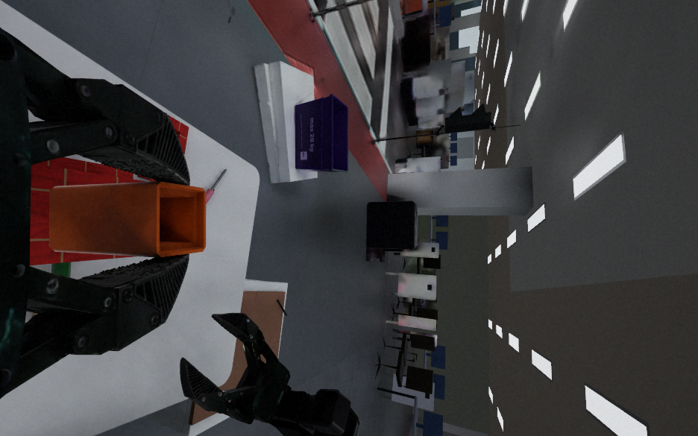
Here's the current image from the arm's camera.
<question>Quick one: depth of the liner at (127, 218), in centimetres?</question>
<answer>15.0 centimetres from the camera.</answer>
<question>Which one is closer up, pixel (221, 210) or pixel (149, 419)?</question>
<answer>The nearer one is pixel (221, 210).</answer>
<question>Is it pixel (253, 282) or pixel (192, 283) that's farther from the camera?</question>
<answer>Pixel (253, 282) lies farther out.</answer>
